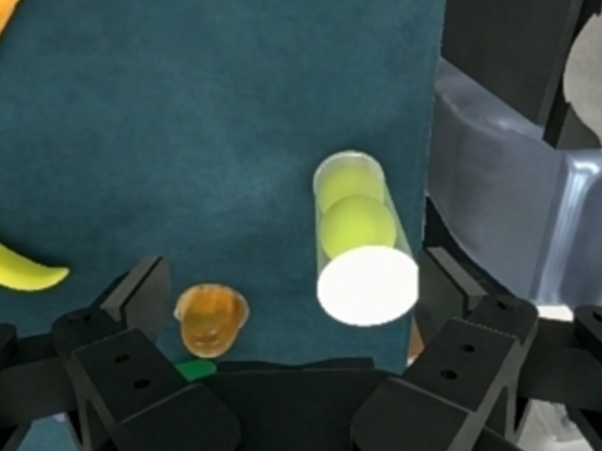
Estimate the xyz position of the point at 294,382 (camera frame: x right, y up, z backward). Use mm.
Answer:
(-2, -27, -81)

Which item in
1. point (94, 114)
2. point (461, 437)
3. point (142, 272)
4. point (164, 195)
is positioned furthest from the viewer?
point (164, 195)

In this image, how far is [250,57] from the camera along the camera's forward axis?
1.185 ft

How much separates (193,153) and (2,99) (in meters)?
0.184

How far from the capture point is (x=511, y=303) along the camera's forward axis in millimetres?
102

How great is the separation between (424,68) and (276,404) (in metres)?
0.366

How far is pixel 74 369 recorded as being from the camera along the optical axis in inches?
3.28

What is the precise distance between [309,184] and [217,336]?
0.205 metres

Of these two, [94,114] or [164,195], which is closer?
[94,114]

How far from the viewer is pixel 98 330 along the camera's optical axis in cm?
9.6

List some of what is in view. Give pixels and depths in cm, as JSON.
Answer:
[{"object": "transparent canister", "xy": [353, 213], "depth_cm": 32.2}, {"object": "orange snack cup", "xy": [202, 336], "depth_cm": 49.3}]

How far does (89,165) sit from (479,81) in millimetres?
475

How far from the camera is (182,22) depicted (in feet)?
1.118

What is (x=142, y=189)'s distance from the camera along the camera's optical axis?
439 mm

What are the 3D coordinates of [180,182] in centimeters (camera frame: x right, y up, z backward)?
(-12.9, 5.0, -43.6)

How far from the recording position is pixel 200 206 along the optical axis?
0.454 metres

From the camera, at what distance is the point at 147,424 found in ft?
0.198

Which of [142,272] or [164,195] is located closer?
[142,272]
